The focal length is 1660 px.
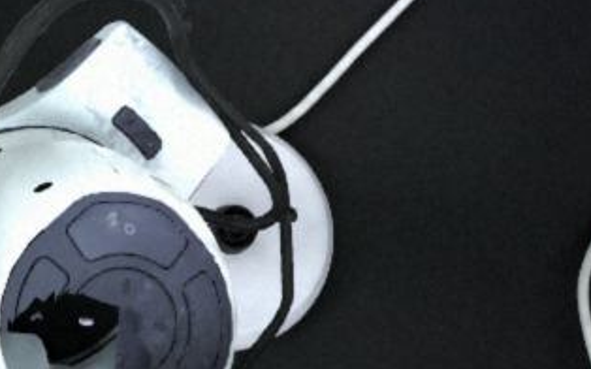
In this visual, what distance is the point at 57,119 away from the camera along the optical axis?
596mm

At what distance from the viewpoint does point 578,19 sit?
3.573 feet

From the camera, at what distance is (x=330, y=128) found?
1.017 meters

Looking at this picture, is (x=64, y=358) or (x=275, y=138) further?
(x=275, y=138)

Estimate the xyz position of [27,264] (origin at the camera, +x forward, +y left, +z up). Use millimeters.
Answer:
(461, 75, -22)

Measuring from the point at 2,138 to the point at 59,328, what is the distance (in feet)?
0.236

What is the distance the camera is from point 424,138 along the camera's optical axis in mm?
1038

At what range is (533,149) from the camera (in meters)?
1.063

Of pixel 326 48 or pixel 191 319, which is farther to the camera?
pixel 326 48

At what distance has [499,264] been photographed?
1.042 meters

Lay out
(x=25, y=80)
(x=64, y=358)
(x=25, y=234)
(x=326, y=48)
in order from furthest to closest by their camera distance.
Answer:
(x=326, y=48) > (x=25, y=80) > (x=64, y=358) > (x=25, y=234)

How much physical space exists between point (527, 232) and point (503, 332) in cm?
6.6

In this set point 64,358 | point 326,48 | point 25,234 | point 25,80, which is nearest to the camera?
point 25,234

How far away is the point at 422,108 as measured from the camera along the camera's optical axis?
1041 millimetres

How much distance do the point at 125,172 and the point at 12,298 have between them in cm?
5.6

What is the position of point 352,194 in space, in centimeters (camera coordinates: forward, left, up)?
(101.6, -3.5, -0.6)

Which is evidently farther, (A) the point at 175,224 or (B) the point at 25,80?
(B) the point at 25,80

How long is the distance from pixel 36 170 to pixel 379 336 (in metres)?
0.535

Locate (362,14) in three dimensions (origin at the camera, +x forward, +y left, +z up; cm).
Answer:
(103.6, -4.2, 10.6)

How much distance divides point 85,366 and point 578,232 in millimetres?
539

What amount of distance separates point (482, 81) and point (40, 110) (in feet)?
1.678

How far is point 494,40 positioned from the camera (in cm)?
106.5

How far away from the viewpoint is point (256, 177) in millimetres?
971
